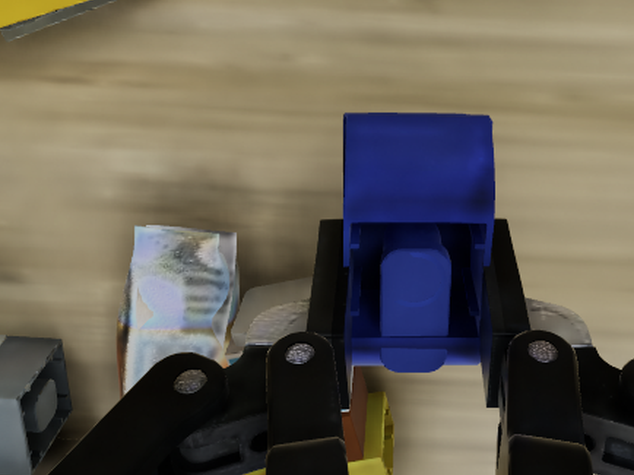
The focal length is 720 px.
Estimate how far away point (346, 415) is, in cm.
22.2
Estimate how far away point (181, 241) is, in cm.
21.7
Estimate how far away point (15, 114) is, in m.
0.221
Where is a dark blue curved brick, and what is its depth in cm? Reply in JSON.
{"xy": [441, 218], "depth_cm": 14.6}
